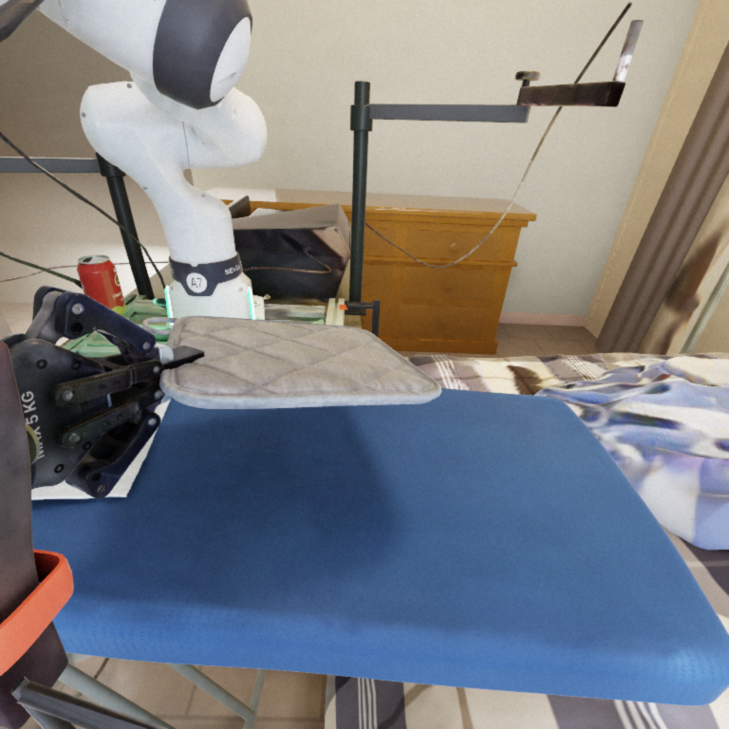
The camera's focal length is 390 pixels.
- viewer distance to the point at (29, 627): 12.6 cm
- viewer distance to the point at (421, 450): 43.5 cm
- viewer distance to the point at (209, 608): 27.6 cm
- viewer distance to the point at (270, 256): 95.4 cm
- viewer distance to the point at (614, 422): 68.3 cm
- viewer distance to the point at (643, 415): 69.0 cm
